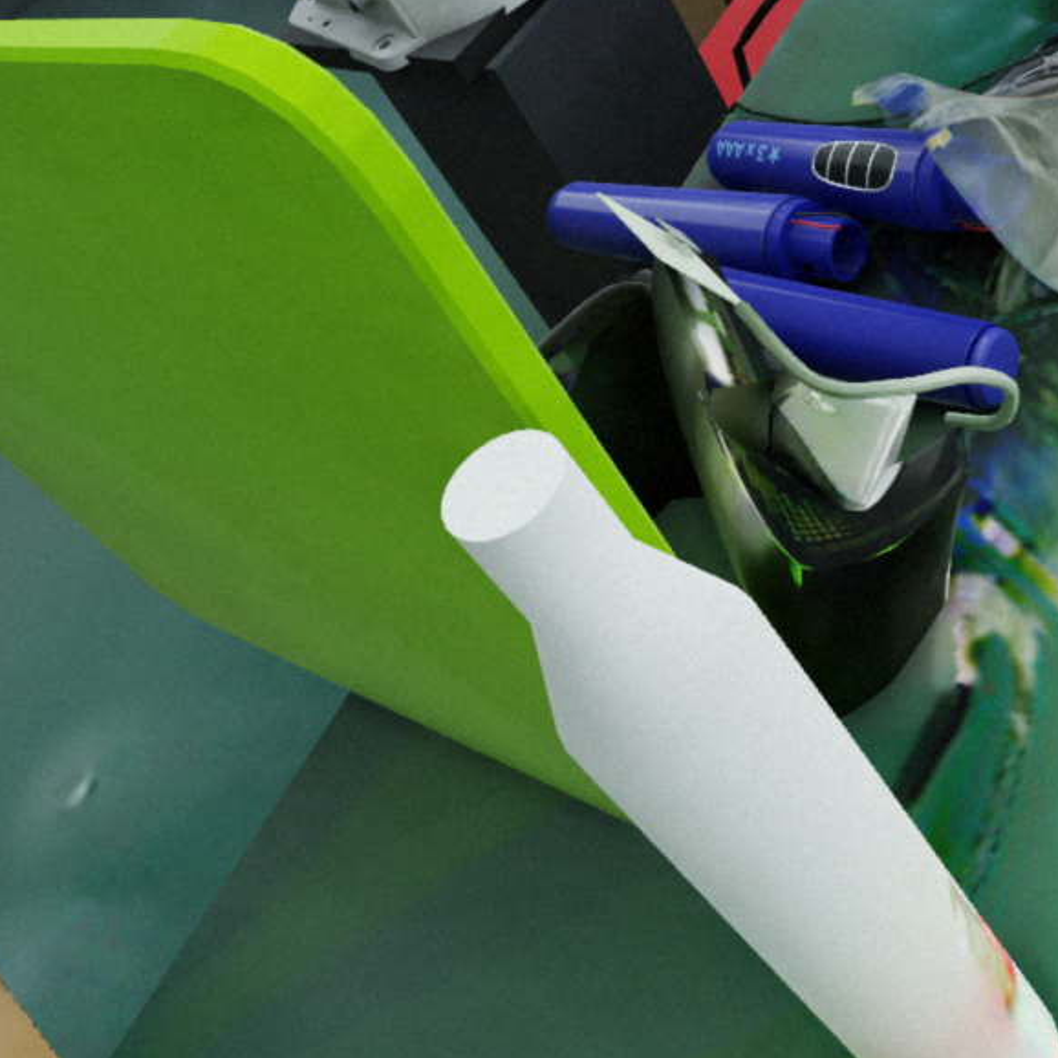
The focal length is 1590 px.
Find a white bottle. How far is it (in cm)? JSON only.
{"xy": [866, 896], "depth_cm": 33.3}
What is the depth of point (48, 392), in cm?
49.9
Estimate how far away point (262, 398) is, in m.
0.387
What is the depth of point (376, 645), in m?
0.530
